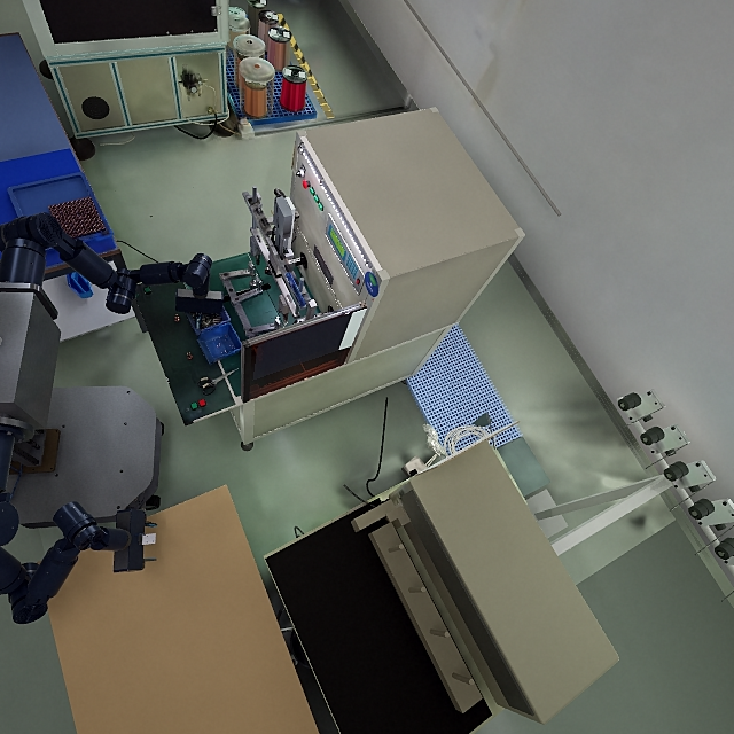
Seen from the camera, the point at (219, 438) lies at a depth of 2.48 meters.
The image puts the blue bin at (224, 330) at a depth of 1.92 meters.
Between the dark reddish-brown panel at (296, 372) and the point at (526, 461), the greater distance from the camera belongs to the point at (526, 461).
